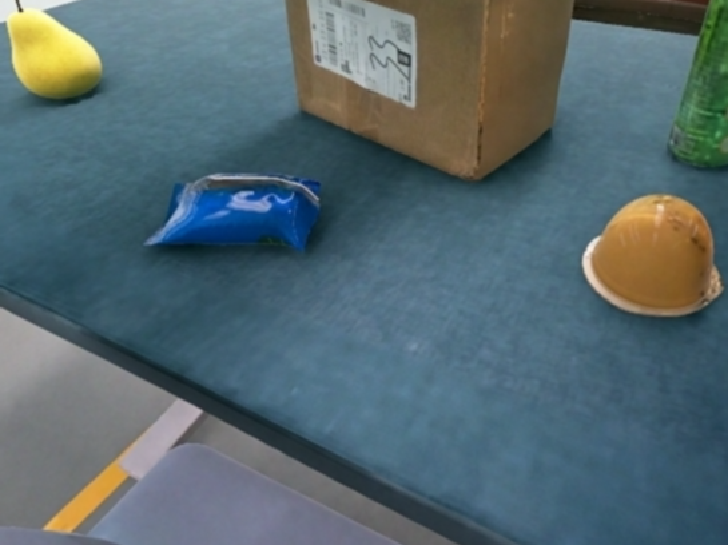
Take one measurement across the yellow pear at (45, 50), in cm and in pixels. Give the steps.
Real size ≈ 7.2 cm
Edges: (23, 83), (63, 26)
Apparent size = √((63 − 23)² + (83 − 26)²) = 70 px
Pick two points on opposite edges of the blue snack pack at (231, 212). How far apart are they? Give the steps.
Real size ≈ 5.1 cm
Edges: (230, 244), (233, 173)
Apparent size = √((233 − 230)² + (244 − 173)²) = 71 px
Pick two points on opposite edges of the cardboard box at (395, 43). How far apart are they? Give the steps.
Real size ≈ 25.3 cm
Edges: (288, 25), (562, 71)
Apparent size = √((562 − 288)² + (71 − 25)²) = 278 px
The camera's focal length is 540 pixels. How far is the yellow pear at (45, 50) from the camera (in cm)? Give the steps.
Depth = focal length × real size / apparent size = 540 × 7.2 / 70 = 55.5 cm
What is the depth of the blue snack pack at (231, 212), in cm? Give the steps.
Depth = focal length × real size / apparent size = 540 × 5.1 / 71 = 38.8 cm
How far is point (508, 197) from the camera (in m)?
0.435
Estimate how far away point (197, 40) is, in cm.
72.5
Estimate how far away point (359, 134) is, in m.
0.509
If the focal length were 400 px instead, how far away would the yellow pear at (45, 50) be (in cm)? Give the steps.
Depth = focal length × real size / apparent size = 400 × 7.2 / 70 = 41.1 cm
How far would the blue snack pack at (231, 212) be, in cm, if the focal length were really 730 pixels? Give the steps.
Depth = focal length × real size / apparent size = 730 × 5.1 / 71 = 52.4 cm
